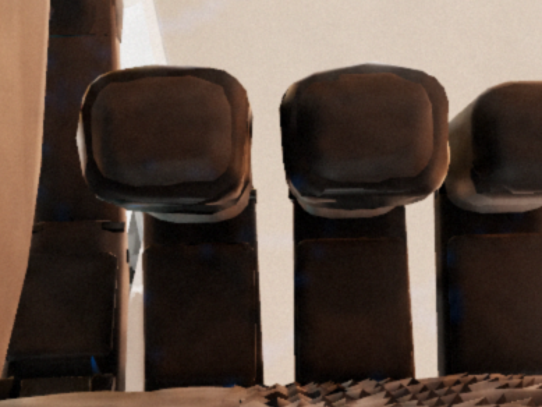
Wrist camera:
Which of pixel <422, 134> and pixel <478, 285> is at the greater distance from the camera?
1: pixel <422, 134> 2: pixel <478, 285>
Answer: 2
For pixel <233, 375> and pixel <272, 220>, which is farther from the camera?
1: pixel <272, 220> 2: pixel <233, 375>
Answer: 1
Can you tell me whether pixel <245, 275> or pixel <436, 41> is closer to the camera?
1: pixel <436, 41> 2: pixel <245, 275>
Answer: 2
Straight-line distance, pixel <272, 220> to pixel <478, 285>?
1: 0.170 meters 2: 0.321 meters 3: 0.607 meters 4: 1.146 meters
Answer: 1
I need the actual distance from pixel <422, 134> to pixel <190, 290>, not the on-screen one.
1: 0.051 meters 2: 0.093 meters
Answer: 1
Quick one: depth of pixel <190, 290>?
1: 0.036 meters 2: 0.056 meters 3: 0.086 meters 4: 0.134 meters
Answer: 4
How far apart are pixel <233, 375> and pixel <436, 41> in real space, point to point?
1: 0.239 meters 2: 0.120 meters 3: 0.478 meters 4: 0.060 meters
Answer: 1
